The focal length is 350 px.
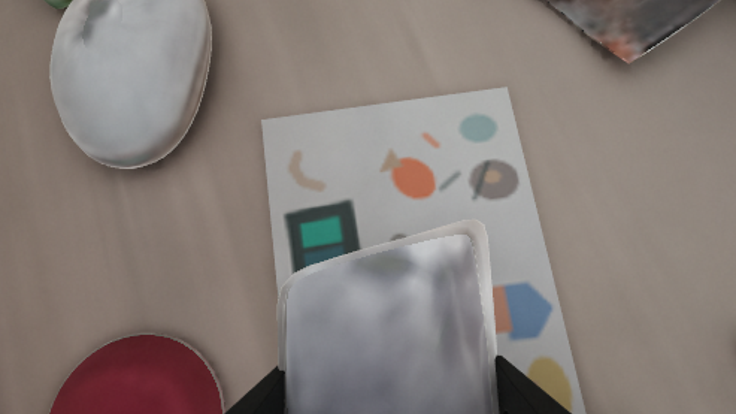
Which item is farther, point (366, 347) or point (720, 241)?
point (720, 241)

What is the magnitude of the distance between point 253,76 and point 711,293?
29.1 centimetres

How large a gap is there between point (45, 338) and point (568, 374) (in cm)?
27.7

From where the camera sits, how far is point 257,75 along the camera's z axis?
0.230 meters

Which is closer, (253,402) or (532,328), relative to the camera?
(253,402)

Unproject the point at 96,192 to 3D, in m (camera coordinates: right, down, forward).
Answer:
(-0.159, -0.008, 0.214)

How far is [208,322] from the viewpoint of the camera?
0.188 meters

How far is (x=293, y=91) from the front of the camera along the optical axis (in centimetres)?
22.5

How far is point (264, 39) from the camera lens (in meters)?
0.237

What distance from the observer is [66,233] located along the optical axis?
0.208 metres

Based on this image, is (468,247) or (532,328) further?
(532,328)

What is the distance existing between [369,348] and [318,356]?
15mm

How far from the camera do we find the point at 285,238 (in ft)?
0.645

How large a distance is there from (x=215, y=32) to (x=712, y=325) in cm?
33.7

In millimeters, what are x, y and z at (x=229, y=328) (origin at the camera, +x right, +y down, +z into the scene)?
(-74, 66, 187)

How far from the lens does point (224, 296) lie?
192mm

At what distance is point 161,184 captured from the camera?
21.3 centimetres

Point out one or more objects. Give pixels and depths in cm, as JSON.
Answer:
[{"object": "small shiny tissue pack", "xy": [357, 408], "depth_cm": 9.5}, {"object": "white mouse", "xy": [130, 75], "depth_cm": 19.1}]
